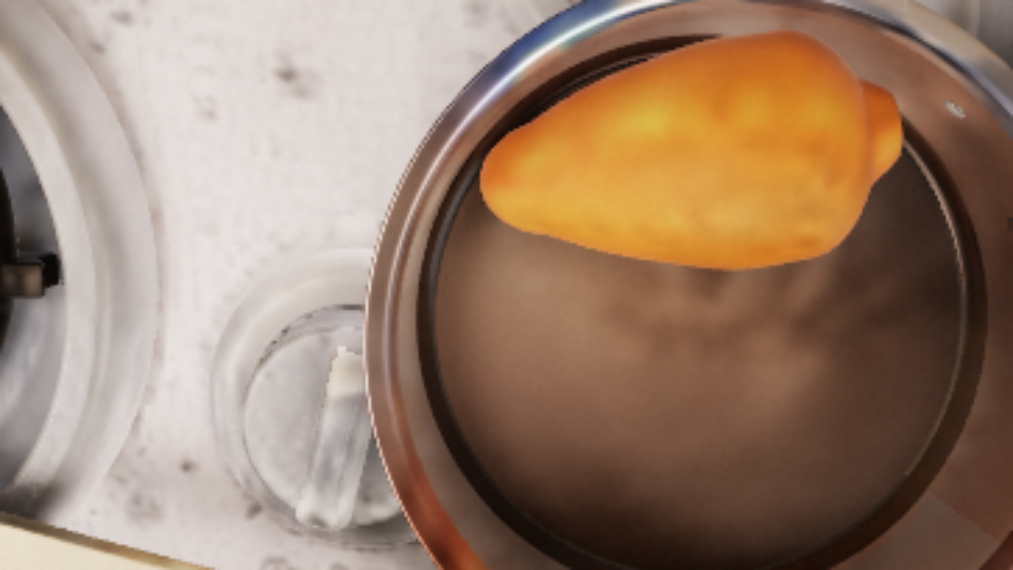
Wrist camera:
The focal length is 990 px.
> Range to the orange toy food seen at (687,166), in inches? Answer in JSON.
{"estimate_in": 4.9}
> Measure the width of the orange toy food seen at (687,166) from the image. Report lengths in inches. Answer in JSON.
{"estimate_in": 1.2}
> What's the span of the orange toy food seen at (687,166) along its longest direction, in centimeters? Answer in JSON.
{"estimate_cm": 5.6}
